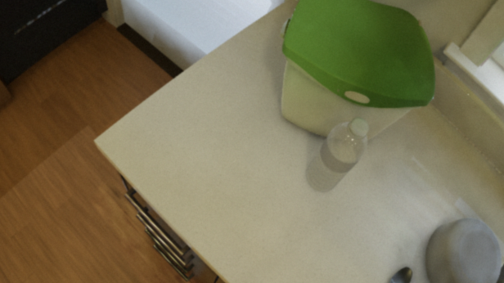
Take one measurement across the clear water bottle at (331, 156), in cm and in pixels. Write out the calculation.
Actual size ≈ 6.1 cm
Opposite edges: (320, 147), (350, 170)
Apparent size = √((350 − 320)² + (170 − 147)²) = 38 px
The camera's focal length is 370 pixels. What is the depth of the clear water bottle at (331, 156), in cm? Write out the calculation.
Distance = focal length × actual size ÷ apparent size = 370 × 6.1 ÷ 38 = 59.4 cm
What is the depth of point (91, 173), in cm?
162.2
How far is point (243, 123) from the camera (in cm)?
72.1
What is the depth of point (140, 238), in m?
1.512
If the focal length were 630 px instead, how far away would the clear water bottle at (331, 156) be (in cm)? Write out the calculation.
Distance = focal length × actual size ÷ apparent size = 630 × 6.1 ÷ 38 = 101.1 cm
